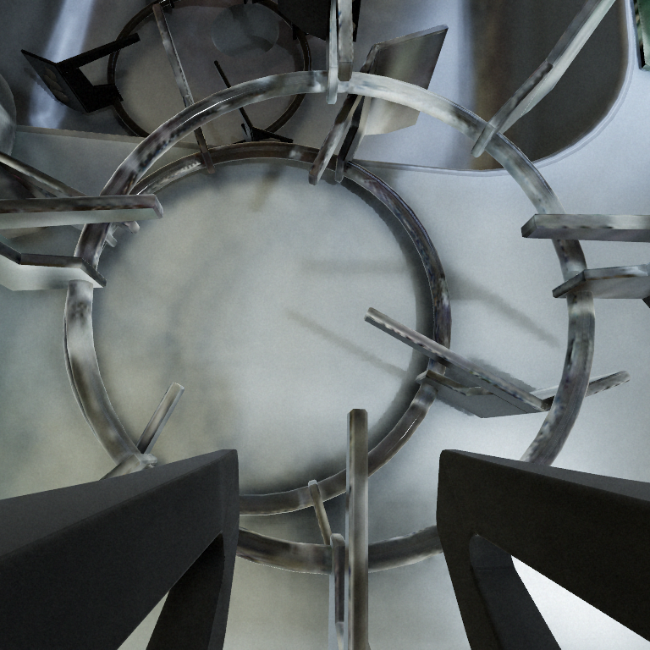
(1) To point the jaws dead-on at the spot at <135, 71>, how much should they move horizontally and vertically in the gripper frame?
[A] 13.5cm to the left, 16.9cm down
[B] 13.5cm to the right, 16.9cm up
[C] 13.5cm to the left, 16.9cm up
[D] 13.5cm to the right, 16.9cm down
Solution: [C] 13.5cm to the left, 16.9cm up
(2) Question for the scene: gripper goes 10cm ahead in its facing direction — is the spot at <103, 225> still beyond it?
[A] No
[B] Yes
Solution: [A] No
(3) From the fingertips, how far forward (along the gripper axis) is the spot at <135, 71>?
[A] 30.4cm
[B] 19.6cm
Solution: [A] 30.4cm
